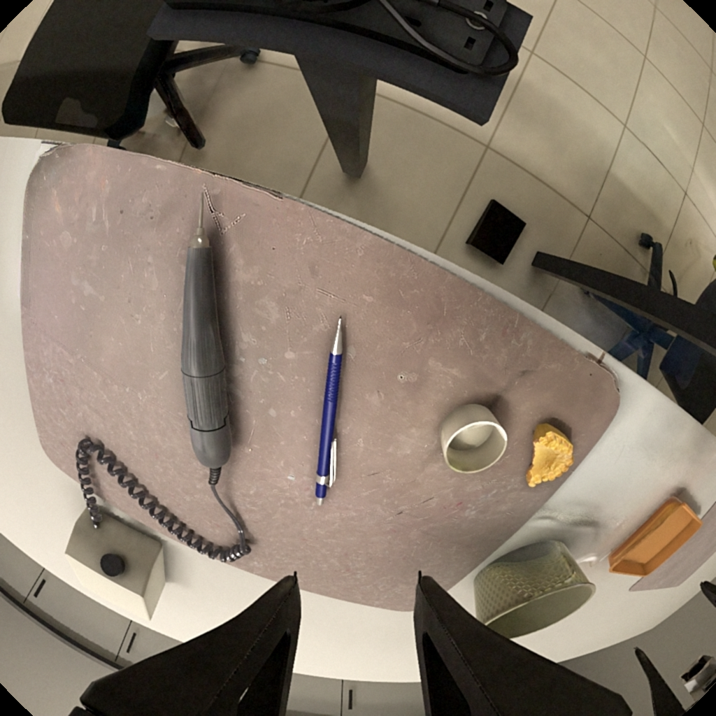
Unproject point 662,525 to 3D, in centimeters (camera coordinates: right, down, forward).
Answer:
(48.0, 26.4, 31.9)

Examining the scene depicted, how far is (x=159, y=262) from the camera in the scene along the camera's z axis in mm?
182

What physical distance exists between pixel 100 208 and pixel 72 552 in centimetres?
37.8

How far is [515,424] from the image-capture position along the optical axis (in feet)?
0.753

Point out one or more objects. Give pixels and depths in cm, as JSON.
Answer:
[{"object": "coiled handpiece cord", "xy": [87, 482], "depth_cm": 25.3}, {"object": "yellow plaster dental cast", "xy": [555, 445], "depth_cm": 21.4}, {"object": "white cup", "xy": [469, 441], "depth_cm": 23.3}, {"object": "orange tray", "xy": [635, 554], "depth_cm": 34.9}, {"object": "grey rotary handpiece", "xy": [210, 356], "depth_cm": 18.4}, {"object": "green basket", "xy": [532, 586], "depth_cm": 24.9}]

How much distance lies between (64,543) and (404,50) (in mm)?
781

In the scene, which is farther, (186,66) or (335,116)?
(186,66)

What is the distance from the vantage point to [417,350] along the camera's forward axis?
0.206 metres

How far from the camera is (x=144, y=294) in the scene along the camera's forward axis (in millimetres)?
191

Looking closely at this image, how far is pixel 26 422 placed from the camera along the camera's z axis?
0.816 ft

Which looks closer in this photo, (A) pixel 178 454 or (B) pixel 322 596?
(A) pixel 178 454

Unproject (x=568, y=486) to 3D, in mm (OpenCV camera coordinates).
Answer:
(206, 125, 264)

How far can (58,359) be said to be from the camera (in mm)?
211

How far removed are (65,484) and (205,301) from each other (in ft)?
1.191

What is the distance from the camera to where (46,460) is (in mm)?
272

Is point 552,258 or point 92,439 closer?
point 92,439

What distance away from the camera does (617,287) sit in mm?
531

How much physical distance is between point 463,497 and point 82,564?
0.432 m
